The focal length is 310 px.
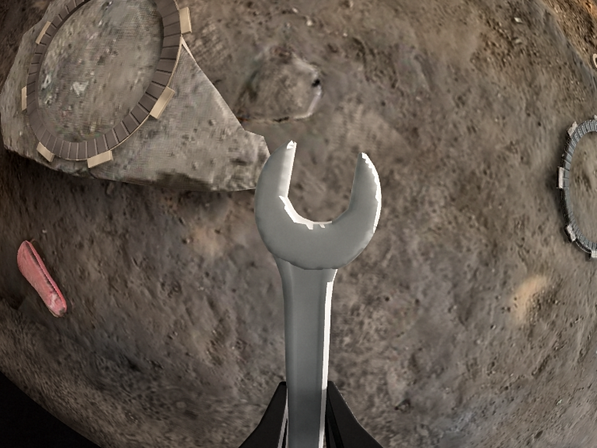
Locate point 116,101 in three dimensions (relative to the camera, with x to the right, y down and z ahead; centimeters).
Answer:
(-9.5, -6.4, 13.1)

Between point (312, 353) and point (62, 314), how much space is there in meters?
0.214

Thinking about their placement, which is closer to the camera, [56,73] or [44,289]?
[56,73]

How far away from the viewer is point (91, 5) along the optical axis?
0.397 ft

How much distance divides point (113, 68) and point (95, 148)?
0.147 ft

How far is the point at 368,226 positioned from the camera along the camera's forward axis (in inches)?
3.85

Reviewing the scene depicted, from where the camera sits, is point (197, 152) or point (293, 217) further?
point (197, 152)

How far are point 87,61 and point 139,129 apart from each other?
6.1 centimetres

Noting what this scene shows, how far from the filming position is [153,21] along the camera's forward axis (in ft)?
0.409

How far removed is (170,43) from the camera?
0.124 m

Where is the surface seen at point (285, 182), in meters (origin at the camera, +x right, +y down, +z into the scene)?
(-0.004, -0.014, 0.100)

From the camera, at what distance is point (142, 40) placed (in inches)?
4.97

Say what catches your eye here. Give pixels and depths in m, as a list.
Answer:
- silver open end wrench (301, 267): 0.103 m
- segmented ring (156, 106): 0.129 m

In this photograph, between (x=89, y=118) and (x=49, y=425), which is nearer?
(x=89, y=118)

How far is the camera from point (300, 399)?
112mm

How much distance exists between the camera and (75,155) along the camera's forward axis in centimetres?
13.2

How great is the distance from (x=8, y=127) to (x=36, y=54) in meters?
0.052

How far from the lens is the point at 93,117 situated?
0.132 meters
